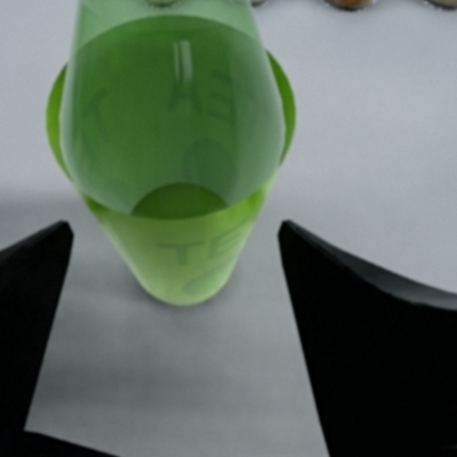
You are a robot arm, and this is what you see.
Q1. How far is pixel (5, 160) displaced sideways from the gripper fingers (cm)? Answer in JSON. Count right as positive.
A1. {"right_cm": -13.0}

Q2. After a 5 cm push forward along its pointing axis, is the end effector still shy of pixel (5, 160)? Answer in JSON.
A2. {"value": true}

